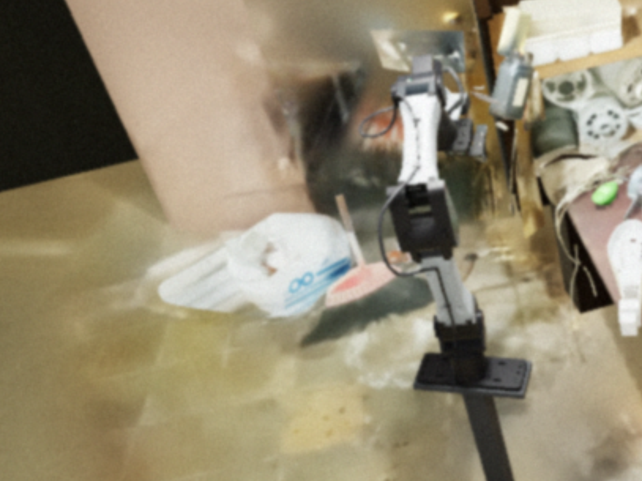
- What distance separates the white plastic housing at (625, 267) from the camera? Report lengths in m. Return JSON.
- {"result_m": 1.75}
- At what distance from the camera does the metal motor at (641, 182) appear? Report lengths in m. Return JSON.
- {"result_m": 1.85}
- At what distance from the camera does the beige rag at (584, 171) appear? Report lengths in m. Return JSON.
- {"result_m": 2.02}
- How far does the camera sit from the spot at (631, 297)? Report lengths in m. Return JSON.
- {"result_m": 1.69}
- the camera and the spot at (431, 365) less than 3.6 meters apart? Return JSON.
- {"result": true}
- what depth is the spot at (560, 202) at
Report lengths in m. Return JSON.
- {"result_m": 1.99}
